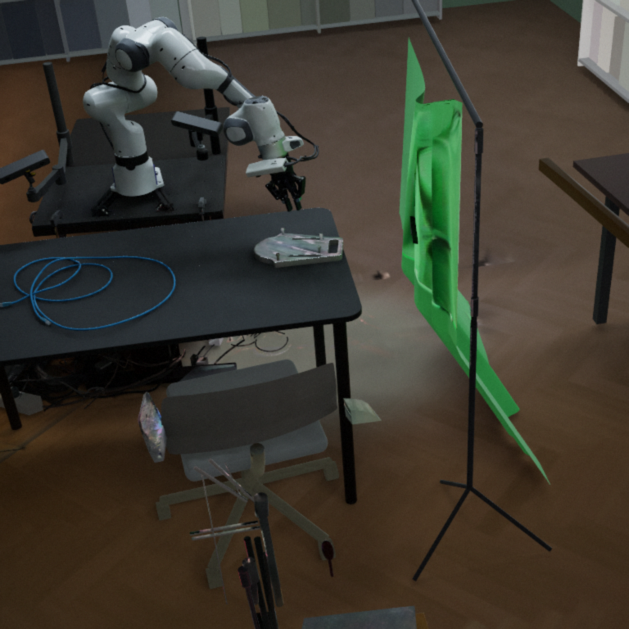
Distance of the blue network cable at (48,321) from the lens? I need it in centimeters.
I'd say 281 cm.
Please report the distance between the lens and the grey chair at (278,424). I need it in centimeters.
Roughly 257 cm.
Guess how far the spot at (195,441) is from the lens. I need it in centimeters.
256 cm or so.
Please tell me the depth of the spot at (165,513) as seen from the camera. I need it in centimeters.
That's 314 cm.
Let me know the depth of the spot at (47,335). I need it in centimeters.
I'd estimate 277 cm.
